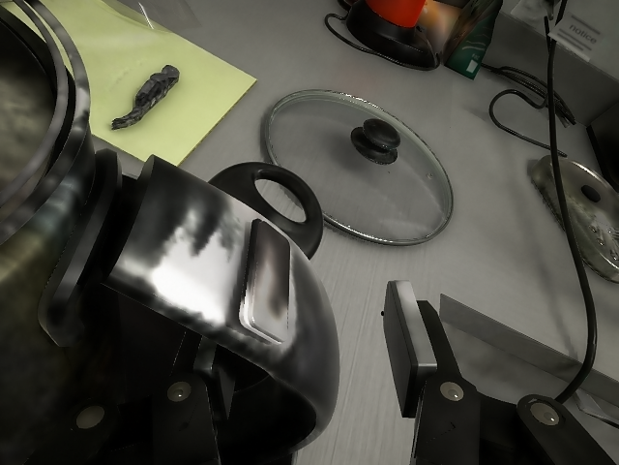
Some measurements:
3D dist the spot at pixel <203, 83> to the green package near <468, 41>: 0.520m
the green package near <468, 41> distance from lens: 0.754m
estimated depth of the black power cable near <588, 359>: 0.434m
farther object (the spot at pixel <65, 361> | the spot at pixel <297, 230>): The spot at pixel <297, 230>
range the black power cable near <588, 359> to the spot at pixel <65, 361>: 0.493m
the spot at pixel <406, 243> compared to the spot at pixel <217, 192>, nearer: The spot at pixel <217, 192>
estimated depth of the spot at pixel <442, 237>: 0.484m
